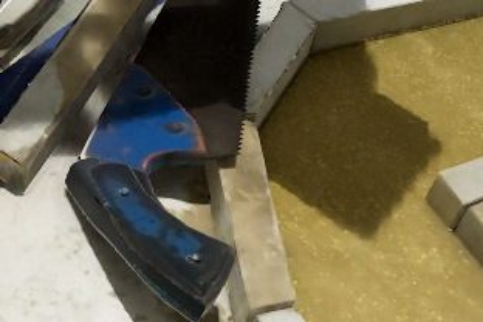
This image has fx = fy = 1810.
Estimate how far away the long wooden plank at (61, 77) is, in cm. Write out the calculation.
Real size ~ 3.5 cm
Edge pixels: (43, 64), (89, 97)
Apparent size = sqrt((89 - 43)**2 + (97 - 64)**2) = 57 px
Depth = focal length * real size / apparent size = 1810 * 3.5 / 57 = 111.1 cm
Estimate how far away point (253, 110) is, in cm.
106.9
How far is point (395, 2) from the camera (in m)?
1.167
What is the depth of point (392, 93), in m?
1.153
